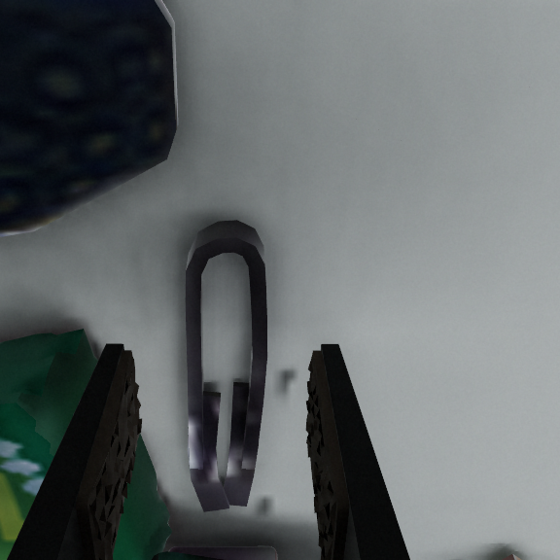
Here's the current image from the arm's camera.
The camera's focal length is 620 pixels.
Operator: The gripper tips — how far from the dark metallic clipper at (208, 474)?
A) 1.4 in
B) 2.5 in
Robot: B
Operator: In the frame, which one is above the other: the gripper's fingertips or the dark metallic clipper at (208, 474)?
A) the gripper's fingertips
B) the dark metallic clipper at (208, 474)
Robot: A
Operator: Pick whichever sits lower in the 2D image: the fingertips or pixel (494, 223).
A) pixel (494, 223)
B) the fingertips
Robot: B
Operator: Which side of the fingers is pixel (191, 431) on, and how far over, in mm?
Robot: 11 mm to the left
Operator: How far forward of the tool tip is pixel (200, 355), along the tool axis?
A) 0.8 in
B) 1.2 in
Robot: A
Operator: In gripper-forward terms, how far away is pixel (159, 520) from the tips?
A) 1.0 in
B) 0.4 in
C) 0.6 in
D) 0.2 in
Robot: A
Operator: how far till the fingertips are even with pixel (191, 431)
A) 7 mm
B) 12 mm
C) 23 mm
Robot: C
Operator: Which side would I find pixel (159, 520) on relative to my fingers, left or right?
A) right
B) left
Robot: B
